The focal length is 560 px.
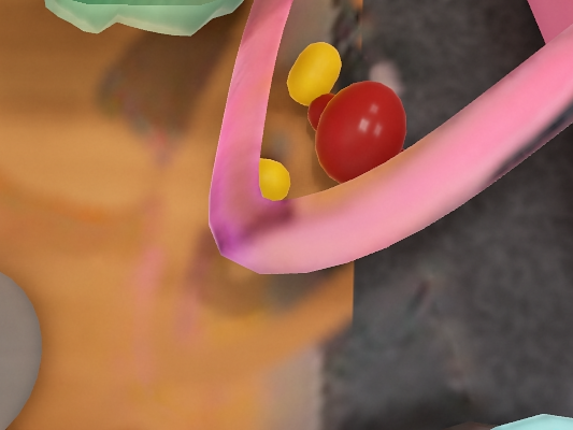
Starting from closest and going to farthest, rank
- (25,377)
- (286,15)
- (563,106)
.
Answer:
1. (563,106)
2. (286,15)
3. (25,377)

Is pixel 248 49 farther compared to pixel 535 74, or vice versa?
pixel 248 49

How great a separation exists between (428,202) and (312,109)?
0.064m

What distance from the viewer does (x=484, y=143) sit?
0.335 feet

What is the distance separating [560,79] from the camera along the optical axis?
0.102m

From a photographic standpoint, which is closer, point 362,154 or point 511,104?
point 511,104

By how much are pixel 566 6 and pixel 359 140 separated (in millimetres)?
66

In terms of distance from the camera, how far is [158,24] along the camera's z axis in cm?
11.8

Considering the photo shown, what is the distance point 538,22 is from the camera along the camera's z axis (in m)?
0.166

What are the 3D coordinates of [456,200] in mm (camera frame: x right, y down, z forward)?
(31, -3, 102)

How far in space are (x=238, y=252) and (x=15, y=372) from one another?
0.257 ft

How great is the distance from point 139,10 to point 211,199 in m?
0.042

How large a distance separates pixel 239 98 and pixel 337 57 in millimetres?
40

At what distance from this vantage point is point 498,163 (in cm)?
10.1

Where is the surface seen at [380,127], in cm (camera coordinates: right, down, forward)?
(2.4, -2.2, 14.1)

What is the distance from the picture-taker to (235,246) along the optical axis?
11.2cm

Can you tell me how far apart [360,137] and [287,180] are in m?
0.025

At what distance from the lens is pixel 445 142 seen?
0.104 metres

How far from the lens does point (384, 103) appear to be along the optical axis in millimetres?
143

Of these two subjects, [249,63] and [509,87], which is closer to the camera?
[509,87]

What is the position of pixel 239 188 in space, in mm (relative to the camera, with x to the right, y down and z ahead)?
(-10, -6, 118)

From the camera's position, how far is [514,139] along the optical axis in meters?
0.101

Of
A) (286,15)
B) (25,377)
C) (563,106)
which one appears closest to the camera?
(563,106)
